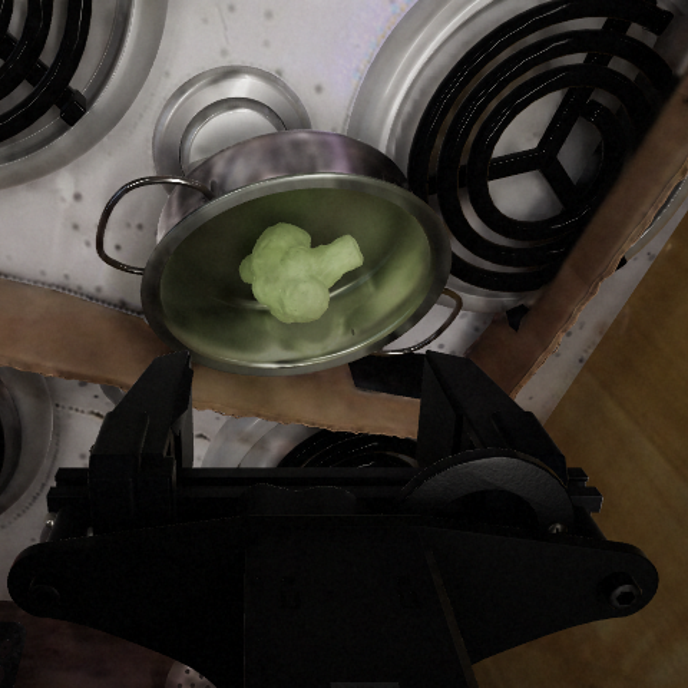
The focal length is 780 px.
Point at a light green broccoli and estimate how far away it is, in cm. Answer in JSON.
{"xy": [304, 274], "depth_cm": 24.0}
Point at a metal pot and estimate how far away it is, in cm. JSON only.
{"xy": [326, 181], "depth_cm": 20.2}
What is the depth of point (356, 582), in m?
0.109
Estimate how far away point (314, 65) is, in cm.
24.1
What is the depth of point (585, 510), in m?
0.139
